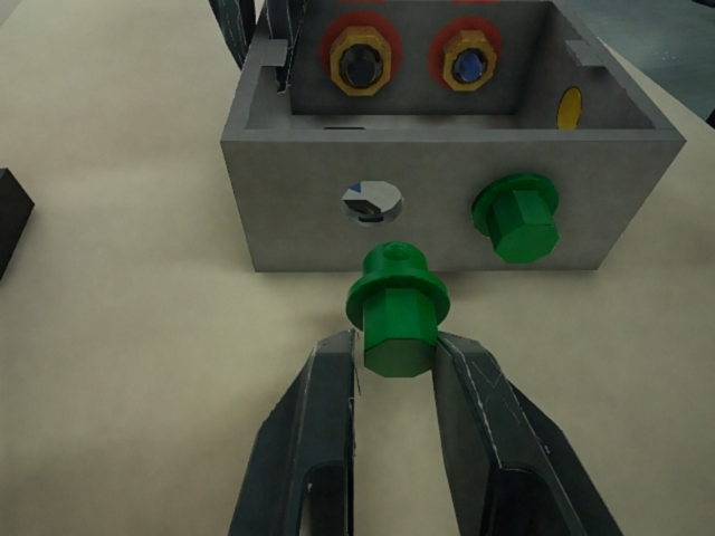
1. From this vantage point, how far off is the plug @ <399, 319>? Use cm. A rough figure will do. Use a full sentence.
The estimated depth of the plug @ <399, 319> from the camera is 9 cm.
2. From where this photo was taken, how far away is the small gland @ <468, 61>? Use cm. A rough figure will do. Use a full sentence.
The small gland @ <468, 61> appears at a camera distance of 19 cm.
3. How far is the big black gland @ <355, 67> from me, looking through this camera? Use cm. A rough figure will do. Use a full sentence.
Relative to the camera, the big black gland @ <355, 67> sits at a depth of 19 cm.
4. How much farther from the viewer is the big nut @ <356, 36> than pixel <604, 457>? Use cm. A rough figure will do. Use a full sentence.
The depth gap between pixel <604, 457> and the farther big nut @ <356, 36> is 6 cm.
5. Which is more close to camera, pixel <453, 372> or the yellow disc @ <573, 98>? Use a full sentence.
In this photo, of pixel <453, 372> and the yellow disc @ <573, 98>, the one closer to the camera is pixel <453, 372>.
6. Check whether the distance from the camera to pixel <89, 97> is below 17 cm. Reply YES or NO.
NO.
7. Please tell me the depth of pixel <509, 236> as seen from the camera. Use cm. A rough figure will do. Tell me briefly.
Pixel <509, 236> lies at roughly 12 cm from the camera.
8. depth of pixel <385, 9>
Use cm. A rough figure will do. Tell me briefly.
The camera's distance to pixel <385, 9> comes out to 18 cm.
